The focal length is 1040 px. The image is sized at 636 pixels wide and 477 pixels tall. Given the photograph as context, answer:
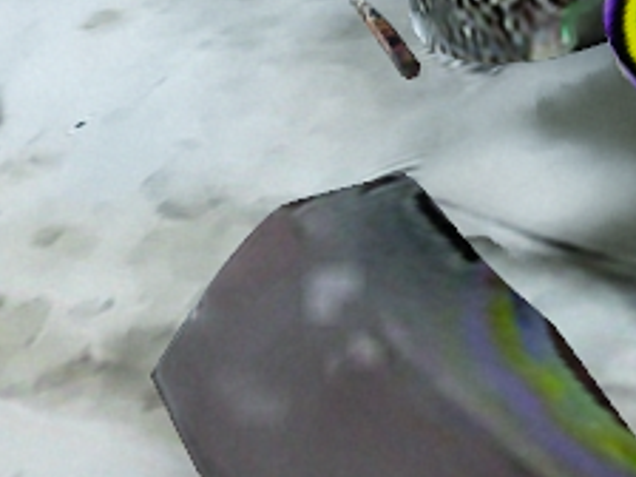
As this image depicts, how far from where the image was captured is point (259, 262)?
17.3 centimetres

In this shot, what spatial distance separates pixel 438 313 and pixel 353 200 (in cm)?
3.7

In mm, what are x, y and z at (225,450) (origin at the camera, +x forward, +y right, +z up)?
(153, -14, -31)

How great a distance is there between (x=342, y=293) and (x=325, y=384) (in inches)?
0.70

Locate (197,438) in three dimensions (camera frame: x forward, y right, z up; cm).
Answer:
(16.1, -1.9, -3.1)

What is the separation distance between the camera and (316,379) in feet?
0.473

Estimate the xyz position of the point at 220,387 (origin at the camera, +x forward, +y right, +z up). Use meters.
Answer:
(0.162, -0.015, -0.023)

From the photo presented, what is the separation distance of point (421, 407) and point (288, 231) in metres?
0.052

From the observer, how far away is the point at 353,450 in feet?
0.435

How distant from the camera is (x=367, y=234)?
0.535ft

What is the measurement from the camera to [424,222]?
0.159 meters

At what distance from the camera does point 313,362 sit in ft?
0.483

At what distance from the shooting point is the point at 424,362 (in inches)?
5.30

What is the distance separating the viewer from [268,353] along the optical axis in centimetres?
15.7

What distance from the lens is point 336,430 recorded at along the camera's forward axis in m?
0.136
